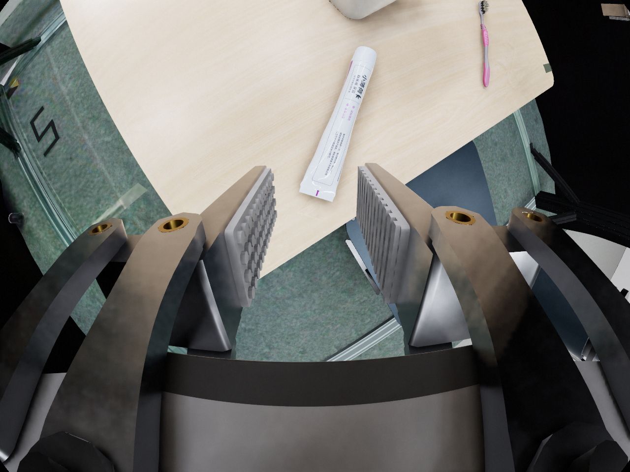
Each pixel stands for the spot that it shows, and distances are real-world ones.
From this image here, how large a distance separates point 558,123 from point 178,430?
1875 mm

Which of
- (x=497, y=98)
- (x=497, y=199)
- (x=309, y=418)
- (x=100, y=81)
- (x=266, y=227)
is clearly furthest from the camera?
(x=497, y=199)

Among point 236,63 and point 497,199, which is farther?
point 497,199

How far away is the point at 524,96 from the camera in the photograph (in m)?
0.356

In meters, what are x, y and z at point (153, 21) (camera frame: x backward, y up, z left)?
(-0.210, 0.266, 0.200)

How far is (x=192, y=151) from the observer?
10.87 inches

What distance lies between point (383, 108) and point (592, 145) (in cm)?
162.2

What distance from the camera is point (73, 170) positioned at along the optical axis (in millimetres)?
682

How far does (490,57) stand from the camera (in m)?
0.319

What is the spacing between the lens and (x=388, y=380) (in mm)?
22

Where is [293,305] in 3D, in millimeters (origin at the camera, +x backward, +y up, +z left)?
(-1040, -277, 88)

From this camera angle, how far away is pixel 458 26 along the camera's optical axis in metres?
0.292

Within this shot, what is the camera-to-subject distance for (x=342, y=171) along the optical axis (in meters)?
0.325

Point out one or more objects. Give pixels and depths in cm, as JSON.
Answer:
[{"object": "white toothpaste tube", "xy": [334, 136], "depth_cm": 28.3}, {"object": "pink toothbrush", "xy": [482, 4], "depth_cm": 27.2}]

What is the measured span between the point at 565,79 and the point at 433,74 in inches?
55.32

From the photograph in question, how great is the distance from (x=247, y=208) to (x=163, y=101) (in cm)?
28.7

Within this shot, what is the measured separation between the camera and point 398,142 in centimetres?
32.9

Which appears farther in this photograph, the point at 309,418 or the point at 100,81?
the point at 100,81
